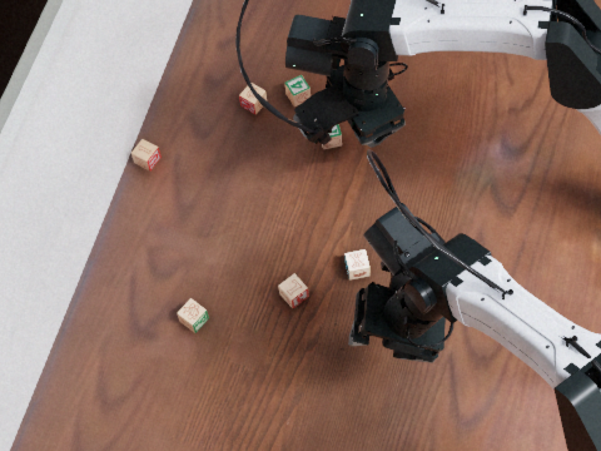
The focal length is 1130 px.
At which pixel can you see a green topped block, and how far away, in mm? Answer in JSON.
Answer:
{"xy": [297, 87], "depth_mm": 1717}

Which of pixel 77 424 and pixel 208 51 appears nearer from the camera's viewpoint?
pixel 77 424

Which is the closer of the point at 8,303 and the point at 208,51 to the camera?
the point at 8,303

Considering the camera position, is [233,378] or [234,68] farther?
[234,68]

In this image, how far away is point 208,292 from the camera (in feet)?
5.23

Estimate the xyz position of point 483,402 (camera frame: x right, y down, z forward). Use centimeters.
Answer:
(24.3, 23.4, 150.0)

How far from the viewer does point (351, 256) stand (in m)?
1.58

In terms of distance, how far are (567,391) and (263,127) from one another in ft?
2.70

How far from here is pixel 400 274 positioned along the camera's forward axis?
1.36 meters

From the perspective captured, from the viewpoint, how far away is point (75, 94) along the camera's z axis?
145.4 cm

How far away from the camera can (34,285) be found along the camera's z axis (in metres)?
1.46

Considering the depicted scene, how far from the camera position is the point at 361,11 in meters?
1.32

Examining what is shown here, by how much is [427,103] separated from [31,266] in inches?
25.72

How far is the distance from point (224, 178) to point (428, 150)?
0.31 metres

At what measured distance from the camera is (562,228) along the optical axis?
5.297 feet

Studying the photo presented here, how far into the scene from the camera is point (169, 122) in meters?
1.73

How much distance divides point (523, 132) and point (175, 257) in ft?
1.80

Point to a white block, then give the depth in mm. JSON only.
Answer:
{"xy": [354, 258], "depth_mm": 1576}

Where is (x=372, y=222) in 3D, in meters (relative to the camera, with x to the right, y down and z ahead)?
(0.104, -0.005, 1.635)
